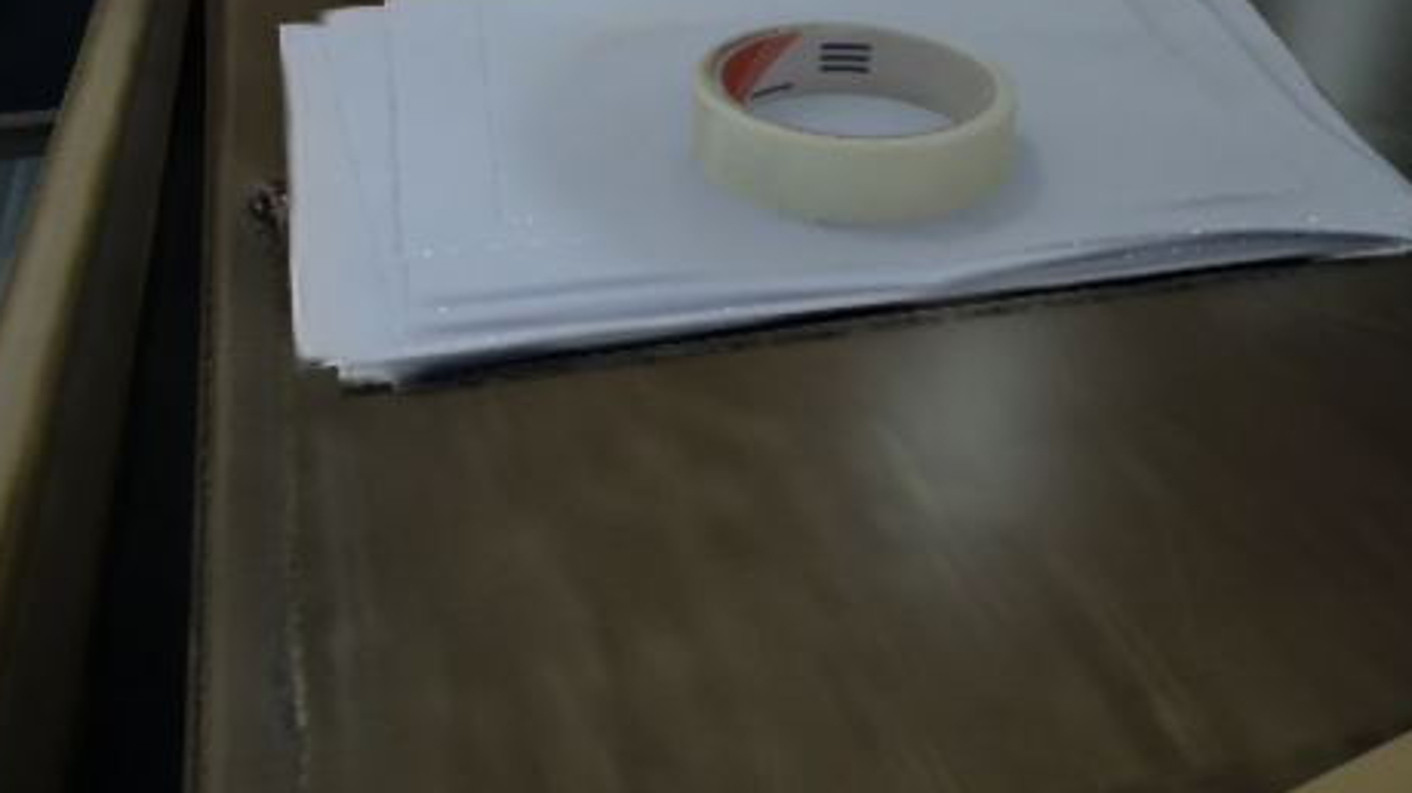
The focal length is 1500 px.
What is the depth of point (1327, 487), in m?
0.325
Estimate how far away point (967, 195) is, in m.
0.416
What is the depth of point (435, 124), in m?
0.460
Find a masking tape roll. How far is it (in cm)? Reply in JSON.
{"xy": [930, 63], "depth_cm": 46.5}
